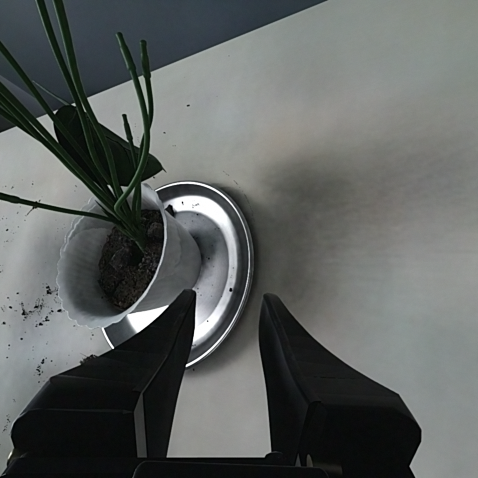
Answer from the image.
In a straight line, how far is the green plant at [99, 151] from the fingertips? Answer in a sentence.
The distance from the fingertips to the green plant at [99, 151] is 0.144 m.
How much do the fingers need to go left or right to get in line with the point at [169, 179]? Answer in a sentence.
Compared with the fingertips, the point at [169, 179] sits off to the side by 0.083 m left.
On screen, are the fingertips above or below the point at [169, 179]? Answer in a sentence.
The fingertips appear below the point at [169, 179] in the image.
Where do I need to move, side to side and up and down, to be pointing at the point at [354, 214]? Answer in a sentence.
The in-plane displacement between the gripper axis and the point at [354, 214] amounts to 0.105 m right and 0.016 m up.
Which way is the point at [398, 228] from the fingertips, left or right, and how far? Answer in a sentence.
To line the gripper up with the point at [398, 228], it needs to move 0.131 m right.
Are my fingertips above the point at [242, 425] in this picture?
Yes.
